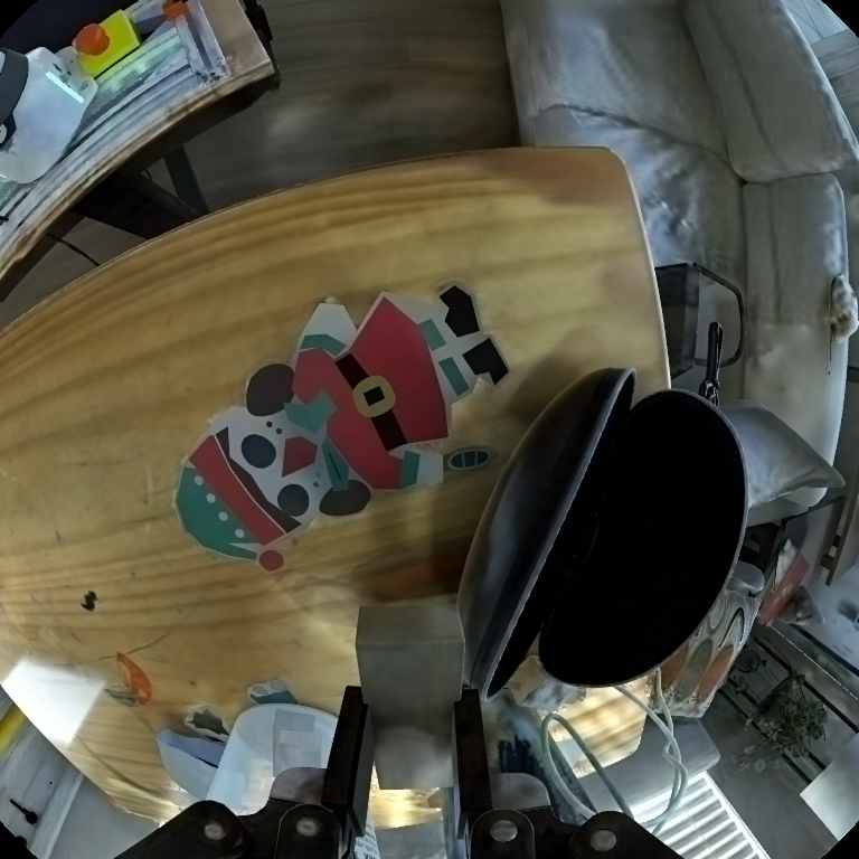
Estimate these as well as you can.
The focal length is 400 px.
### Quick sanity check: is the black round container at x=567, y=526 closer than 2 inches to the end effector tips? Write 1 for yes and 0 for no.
0

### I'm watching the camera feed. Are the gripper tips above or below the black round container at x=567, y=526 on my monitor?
below

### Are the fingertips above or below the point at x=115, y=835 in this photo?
above

